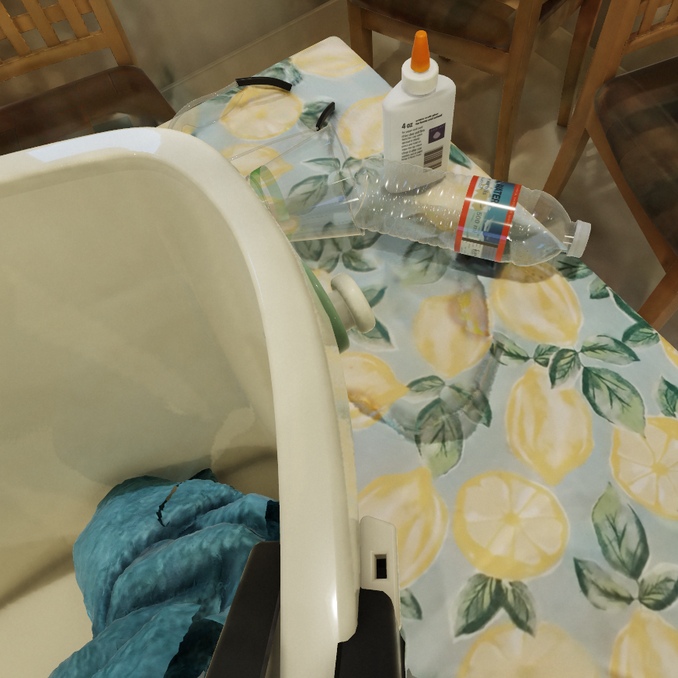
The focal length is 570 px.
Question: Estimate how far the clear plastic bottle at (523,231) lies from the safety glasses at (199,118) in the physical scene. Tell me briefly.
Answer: ~0.354 metres

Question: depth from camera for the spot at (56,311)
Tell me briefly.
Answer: I'd estimate 0.183 metres.

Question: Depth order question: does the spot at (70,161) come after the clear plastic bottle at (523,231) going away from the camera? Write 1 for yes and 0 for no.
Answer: 0

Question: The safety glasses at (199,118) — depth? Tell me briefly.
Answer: Maybe 0.592 metres.

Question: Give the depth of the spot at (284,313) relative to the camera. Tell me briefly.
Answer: It's 0.092 metres away.

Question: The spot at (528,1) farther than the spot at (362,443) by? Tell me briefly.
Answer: Around 0.600 metres deeper.

